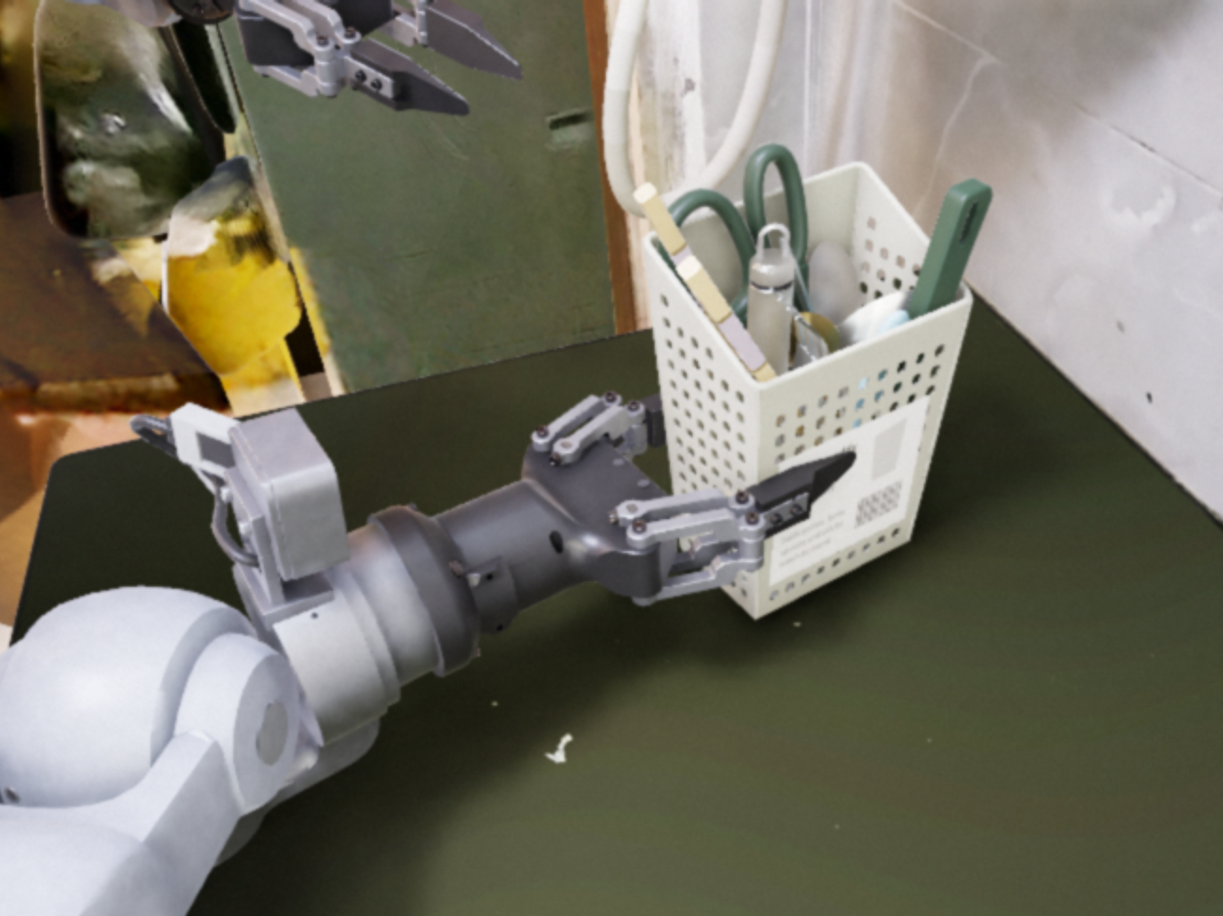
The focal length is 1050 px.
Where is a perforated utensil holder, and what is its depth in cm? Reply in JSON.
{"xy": [794, 557], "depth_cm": 47.8}
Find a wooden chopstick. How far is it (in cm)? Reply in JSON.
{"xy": [661, 217], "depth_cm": 36.7}
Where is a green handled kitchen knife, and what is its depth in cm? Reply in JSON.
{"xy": [952, 213], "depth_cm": 40.4}
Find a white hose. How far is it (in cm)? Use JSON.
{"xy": [633, 21], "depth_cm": 68.3}
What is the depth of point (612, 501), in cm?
42.6
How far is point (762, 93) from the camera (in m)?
0.717
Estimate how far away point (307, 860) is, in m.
0.428
